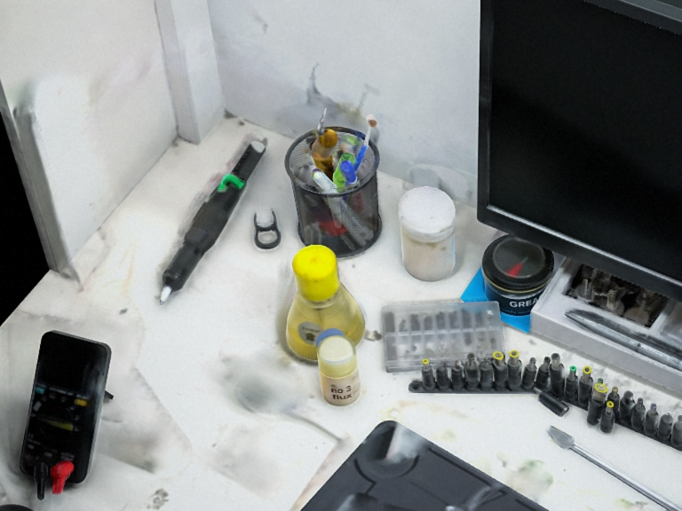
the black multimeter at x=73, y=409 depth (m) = 1.55
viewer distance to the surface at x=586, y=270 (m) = 1.66
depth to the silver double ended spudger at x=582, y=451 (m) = 1.55
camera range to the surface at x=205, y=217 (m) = 1.73
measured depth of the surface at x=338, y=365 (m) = 1.57
